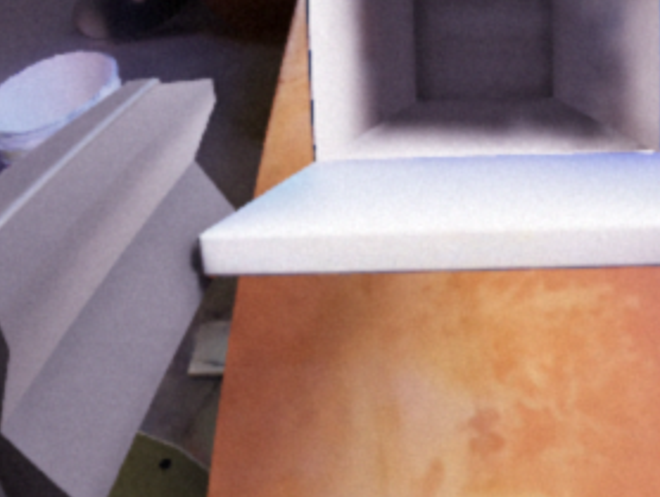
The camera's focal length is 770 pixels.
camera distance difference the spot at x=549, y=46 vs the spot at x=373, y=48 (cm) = 12.3
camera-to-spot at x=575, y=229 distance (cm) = 8.1
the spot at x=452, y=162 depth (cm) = 13.6
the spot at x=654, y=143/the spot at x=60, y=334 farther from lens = spot at x=654, y=143
